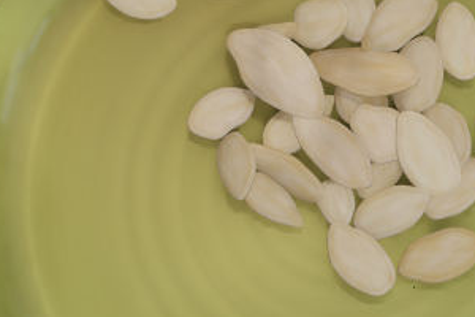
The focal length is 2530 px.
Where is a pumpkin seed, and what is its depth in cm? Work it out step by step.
Location: (463, 62)
Edge pixels: (446, 6), (472, 78)
Span in the image = sqrt((472 - 446)^2 + (78 - 6)^2) = 77 px
Actual span ≈ 1.9 cm
Depth = focal length * actual span / span in the image = 2530 * 1.9 / 77 = 62.4 cm
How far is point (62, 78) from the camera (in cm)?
61.1
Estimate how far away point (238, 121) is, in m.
0.604
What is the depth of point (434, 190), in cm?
59.7
